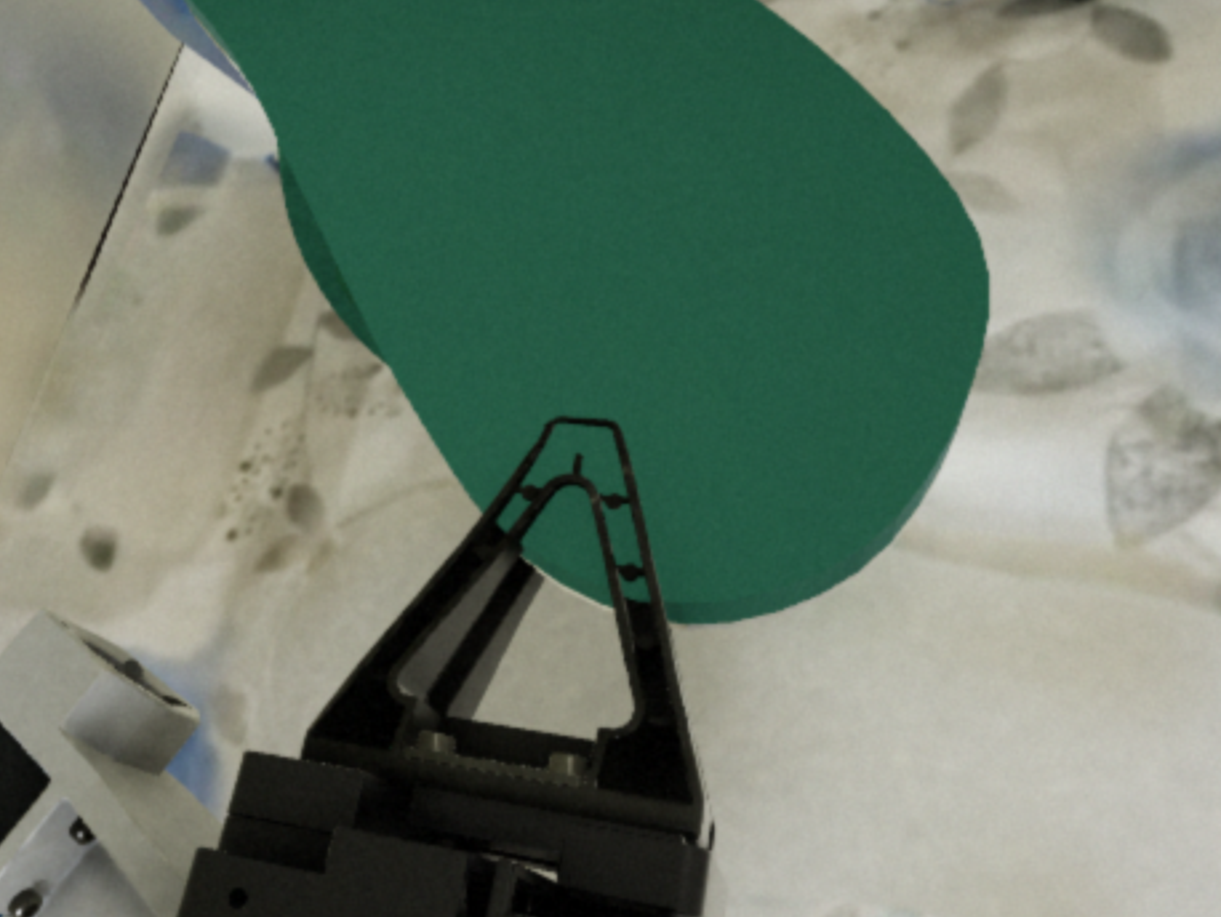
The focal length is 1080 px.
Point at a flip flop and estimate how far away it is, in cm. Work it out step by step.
Location: (571, 217)
Opposite edges: (378, 359), (816, 45)
Apparent size = sqrt((816 - 378)^2 + (359 - 45)^2) = 539 px
Actual size ≈ 10.8 cm
Depth = focal length * actual size / apparent size = 1080 * 10.8 / 539 = 21.6 cm
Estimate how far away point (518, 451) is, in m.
0.199
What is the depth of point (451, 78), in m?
0.238
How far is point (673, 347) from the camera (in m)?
0.199
